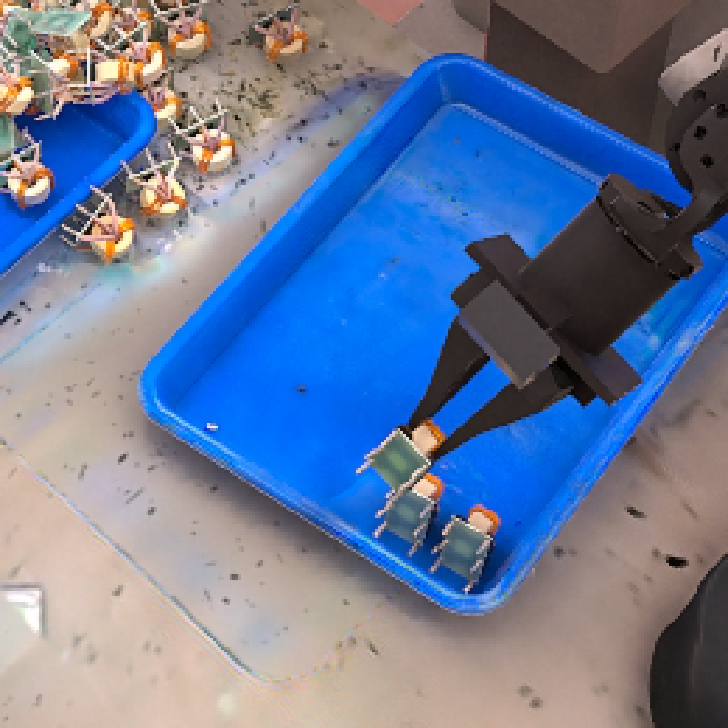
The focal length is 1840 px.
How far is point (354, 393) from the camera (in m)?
1.08
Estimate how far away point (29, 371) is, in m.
1.09
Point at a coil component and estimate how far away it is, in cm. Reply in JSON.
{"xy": [396, 452], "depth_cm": 91.5}
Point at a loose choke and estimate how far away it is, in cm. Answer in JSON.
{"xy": [102, 245], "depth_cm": 111.7}
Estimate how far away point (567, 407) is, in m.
1.07
